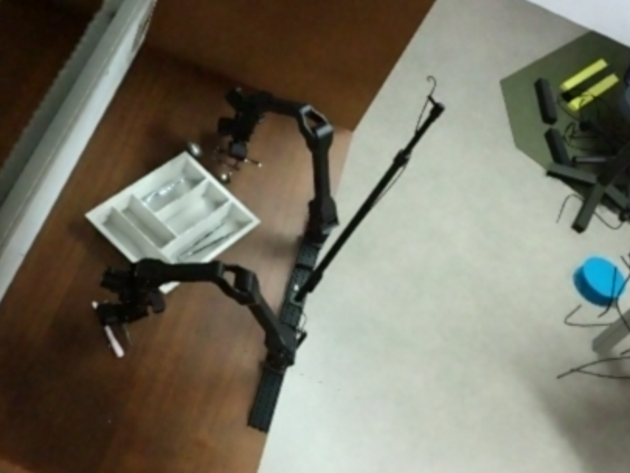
Are the camera and the surface at [93, 275] separated by more than 4 m? True or false?
false
i need the depth for the white cutlery tray @ [194, 213]
[meters]
3.07 m
What's the distance between the surface at [315, 222] and the white cutlery tray @ [194, 213], in meters?
0.37 m
Can you tell how far the surface at [166, 382] is from the camera, in meters?
2.69 m
How far back from the lens is the surface at [75, 11], in meters?
2.20 m
